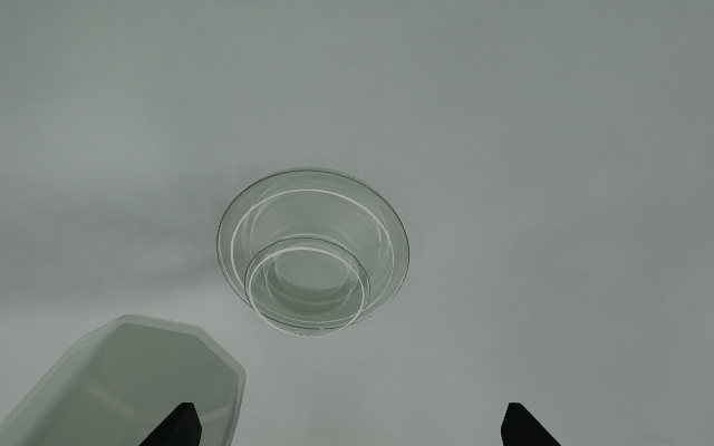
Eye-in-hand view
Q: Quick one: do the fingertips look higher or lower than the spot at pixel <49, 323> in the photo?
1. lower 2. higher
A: 1
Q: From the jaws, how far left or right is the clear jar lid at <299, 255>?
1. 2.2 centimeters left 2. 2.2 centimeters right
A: 1
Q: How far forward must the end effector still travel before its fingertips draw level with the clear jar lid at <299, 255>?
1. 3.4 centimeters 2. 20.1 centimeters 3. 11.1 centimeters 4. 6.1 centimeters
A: 4
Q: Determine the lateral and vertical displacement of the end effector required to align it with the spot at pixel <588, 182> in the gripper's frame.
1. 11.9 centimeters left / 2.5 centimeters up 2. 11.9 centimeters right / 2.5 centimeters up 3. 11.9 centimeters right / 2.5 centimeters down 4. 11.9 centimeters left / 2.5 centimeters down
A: 2
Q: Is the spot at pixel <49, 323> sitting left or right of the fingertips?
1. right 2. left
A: 2
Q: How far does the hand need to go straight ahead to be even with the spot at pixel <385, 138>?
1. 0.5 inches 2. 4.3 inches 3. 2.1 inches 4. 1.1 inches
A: 2
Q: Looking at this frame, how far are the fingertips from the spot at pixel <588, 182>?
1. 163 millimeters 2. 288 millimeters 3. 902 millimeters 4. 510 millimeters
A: 1
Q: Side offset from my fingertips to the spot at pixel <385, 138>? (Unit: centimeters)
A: 1.5 centimeters right
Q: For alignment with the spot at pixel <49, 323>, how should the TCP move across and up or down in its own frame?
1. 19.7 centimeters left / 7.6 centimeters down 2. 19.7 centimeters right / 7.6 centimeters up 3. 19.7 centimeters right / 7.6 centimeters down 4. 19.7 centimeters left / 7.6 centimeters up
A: 1
